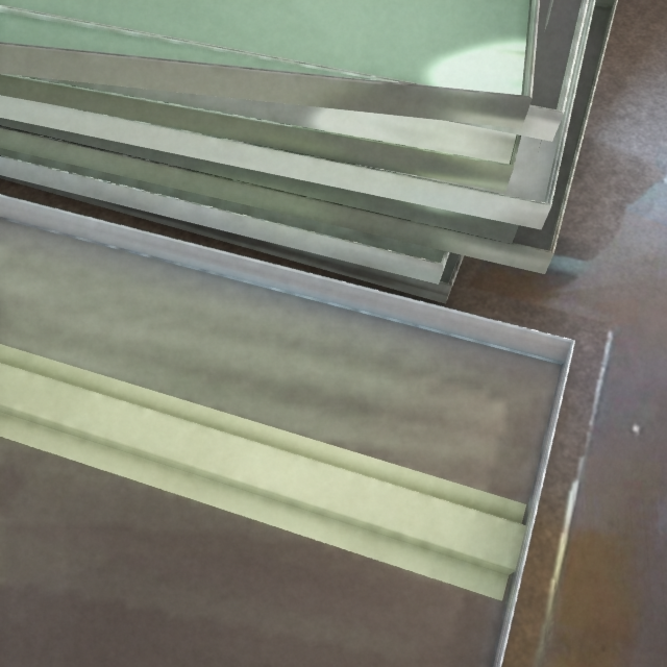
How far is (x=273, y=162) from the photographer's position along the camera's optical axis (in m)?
0.73

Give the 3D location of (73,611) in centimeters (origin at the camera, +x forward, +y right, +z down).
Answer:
(63.9, -17.8, 19.0)

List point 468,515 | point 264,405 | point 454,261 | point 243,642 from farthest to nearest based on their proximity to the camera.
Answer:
point 454,261, point 264,405, point 468,515, point 243,642

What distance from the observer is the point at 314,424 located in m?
0.72

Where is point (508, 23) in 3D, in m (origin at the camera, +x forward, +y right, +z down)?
(0.706, 0.132, -0.235)

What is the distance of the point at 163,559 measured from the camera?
66.0 cm

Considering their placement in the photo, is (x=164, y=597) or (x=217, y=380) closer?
(x=164, y=597)

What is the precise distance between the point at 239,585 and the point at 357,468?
0.12 metres

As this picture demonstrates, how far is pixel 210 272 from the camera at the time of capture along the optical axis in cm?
81.2

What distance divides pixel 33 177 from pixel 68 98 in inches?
6.00

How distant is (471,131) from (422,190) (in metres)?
0.07

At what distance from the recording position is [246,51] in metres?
0.69

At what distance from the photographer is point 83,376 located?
75.0cm

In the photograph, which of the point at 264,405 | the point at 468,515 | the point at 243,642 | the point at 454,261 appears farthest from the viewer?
the point at 454,261

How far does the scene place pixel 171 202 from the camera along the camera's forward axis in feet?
2.71

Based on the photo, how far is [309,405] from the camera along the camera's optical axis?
2.402 ft

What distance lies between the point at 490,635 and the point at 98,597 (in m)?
0.27

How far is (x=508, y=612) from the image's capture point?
24.57 inches

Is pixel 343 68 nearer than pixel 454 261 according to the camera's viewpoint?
Yes

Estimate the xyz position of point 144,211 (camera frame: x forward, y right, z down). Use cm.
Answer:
(87.4, -17.7, -11.5)

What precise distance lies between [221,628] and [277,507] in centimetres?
9.6

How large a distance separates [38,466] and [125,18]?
34.9cm

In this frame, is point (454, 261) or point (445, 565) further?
point (454, 261)
